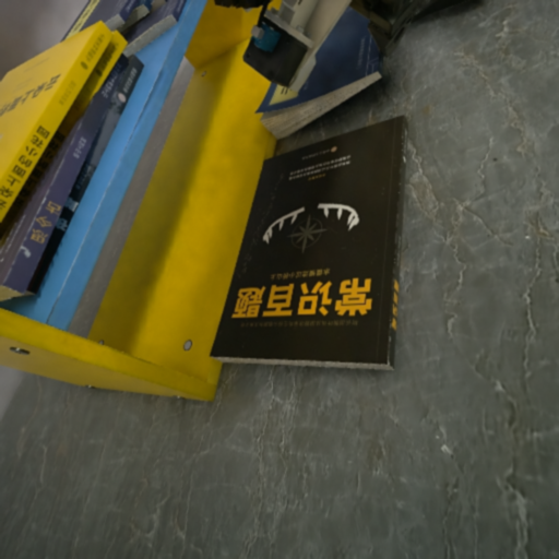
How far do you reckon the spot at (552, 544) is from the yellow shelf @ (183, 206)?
Going straight from the spot at (552, 544) to the yellow shelf @ (183, 206) covers 41.0 cm.
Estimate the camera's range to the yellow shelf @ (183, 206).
The depth of the yellow shelf @ (183, 206) is 44.4 cm.
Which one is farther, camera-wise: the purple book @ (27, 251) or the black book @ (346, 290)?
In terms of distance to the camera, between the purple book @ (27, 251) and the black book @ (346, 290) the larger belongs to the black book.
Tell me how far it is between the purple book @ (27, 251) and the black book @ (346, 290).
In the real scene, the purple book @ (27, 251) and the black book @ (346, 290) are separated by 19.9 cm, point to point.
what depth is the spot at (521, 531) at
Along the camera's viewing axis, the spot at (521, 531) is 17.7 cm out.
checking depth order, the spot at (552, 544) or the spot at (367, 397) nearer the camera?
Of the spot at (552, 544) and the spot at (367, 397), nearest the camera position is the spot at (552, 544).
